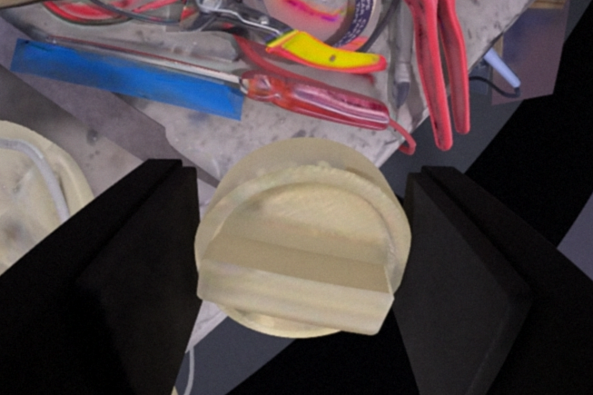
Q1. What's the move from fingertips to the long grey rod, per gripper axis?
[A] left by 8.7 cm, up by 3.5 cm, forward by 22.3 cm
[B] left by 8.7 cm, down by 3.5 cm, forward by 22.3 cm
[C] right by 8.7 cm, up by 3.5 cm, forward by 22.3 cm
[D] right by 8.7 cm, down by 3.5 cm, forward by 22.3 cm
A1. [C] right by 8.7 cm, up by 3.5 cm, forward by 22.3 cm

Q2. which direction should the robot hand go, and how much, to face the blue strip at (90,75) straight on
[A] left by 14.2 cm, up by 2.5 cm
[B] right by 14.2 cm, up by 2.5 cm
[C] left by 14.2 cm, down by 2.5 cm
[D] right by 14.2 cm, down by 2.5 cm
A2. [A] left by 14.2 cm, up by 2.5 cm

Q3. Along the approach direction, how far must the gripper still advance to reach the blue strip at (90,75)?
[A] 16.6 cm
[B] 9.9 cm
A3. [A] 16.6 cm

